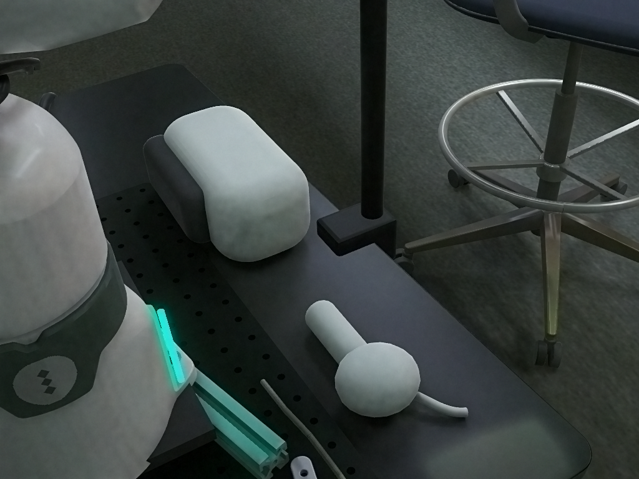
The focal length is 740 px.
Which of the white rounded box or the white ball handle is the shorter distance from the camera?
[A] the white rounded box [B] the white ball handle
[B] the white ball handle
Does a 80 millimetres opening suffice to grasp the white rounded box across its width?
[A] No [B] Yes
[A] No
